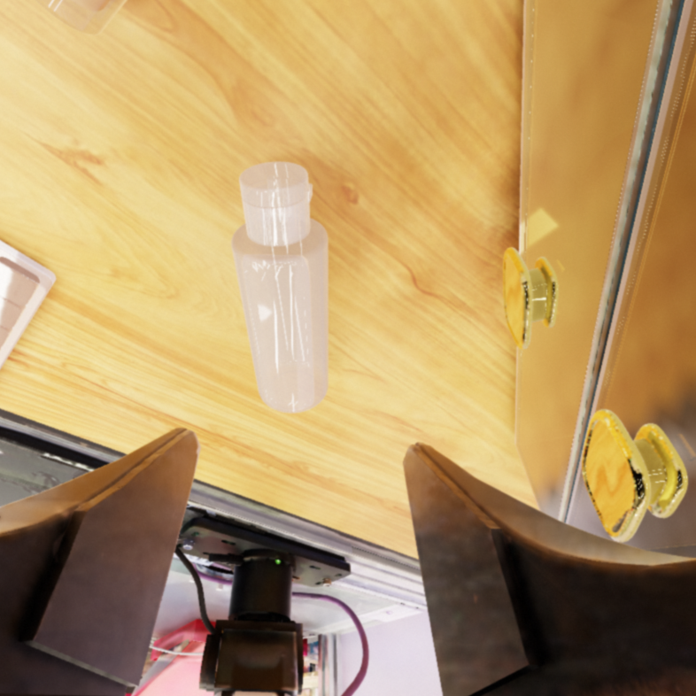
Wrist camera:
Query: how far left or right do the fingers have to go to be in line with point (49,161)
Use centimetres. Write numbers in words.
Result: ten centimetres to the left
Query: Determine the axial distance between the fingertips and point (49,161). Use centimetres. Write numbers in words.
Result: ten centimetres
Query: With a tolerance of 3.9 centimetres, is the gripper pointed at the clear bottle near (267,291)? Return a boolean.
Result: true
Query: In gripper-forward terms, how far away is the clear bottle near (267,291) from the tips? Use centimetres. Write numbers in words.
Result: six centimetres
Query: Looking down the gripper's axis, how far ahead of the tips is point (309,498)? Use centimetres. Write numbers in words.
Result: ten centimetres
